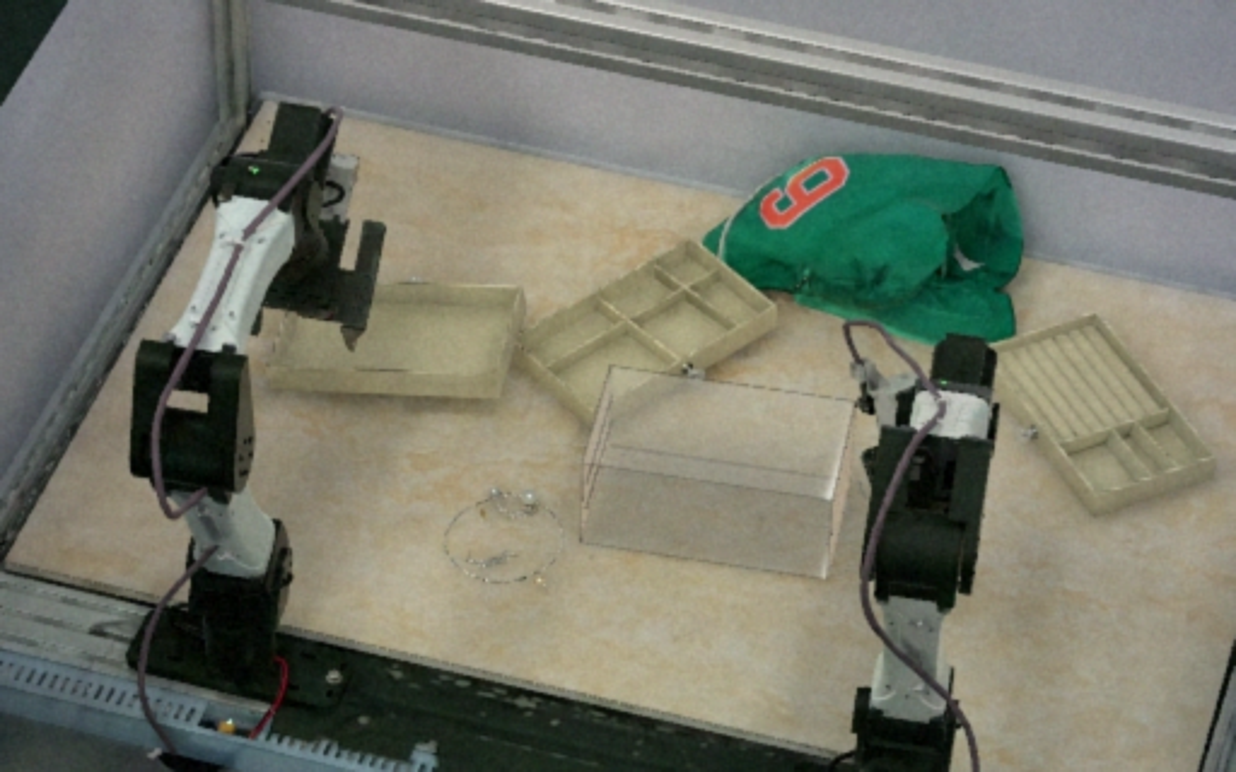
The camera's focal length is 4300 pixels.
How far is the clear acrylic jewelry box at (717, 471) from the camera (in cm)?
397.9
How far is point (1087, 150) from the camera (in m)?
2.852
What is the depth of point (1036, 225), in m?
4.299
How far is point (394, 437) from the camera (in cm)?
409.3
